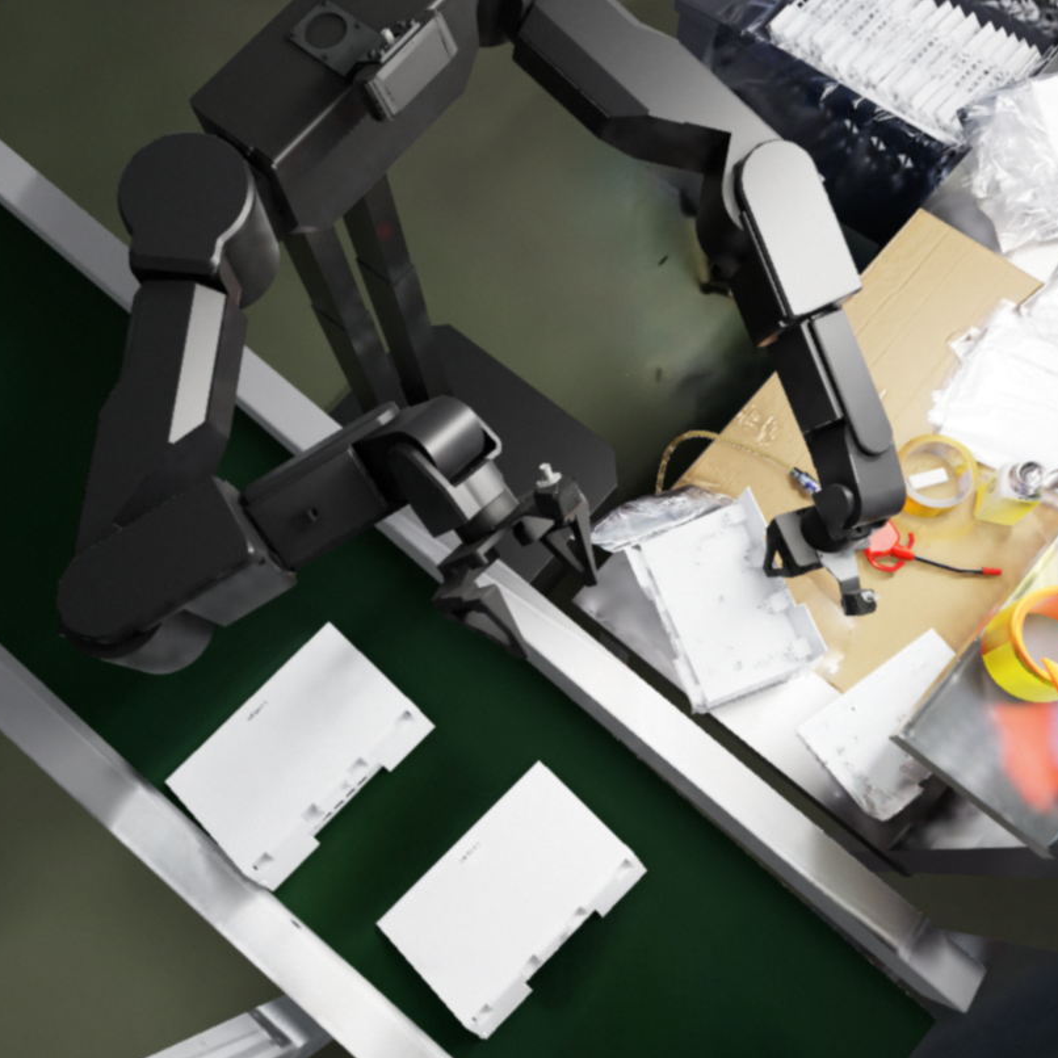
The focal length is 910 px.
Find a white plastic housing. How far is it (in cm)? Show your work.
Position in the image: (551, 852)
Endpoints: (428, 984), (595, 816)
Size in the image = √((595 − 428)² + (984 − 816)²) = 237 px
True size ≈ 22.7 cm
Distance = focal length × true size ÷ size in the image = 910 × 22.7 ÷ 237 = 87.2 cm
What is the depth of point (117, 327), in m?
0.975
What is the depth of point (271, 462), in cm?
95.9
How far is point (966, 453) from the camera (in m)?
1.209
